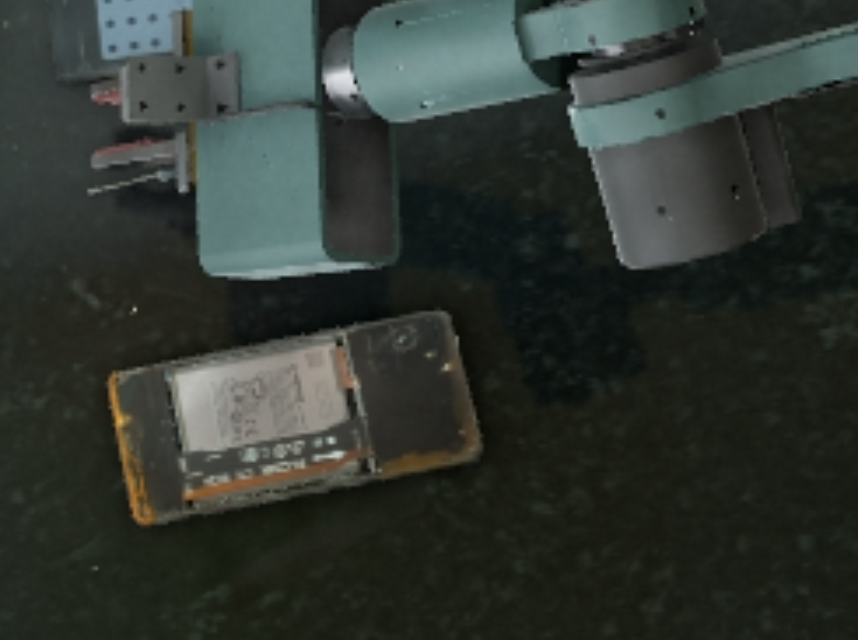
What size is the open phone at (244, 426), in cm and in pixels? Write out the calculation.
Physical size ~ 15.9 cm
Opposite edges: (119, 452), (465, 383)
Size in the image = sqrt((465 - 119)**2 + (452 - 383)**2) = 353 px
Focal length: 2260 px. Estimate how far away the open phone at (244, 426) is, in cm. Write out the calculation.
Depth = focal length * physical size / size in the image = 2260 * 15.9 / 353 = 101.8 cm
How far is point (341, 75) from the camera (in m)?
0.889
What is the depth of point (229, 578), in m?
1.013
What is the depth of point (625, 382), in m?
1.018
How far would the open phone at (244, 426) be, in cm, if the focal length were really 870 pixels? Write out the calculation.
Depth = focal length * physical size / size in the image = 870 * 15.9 / 353 = 39.2 cm
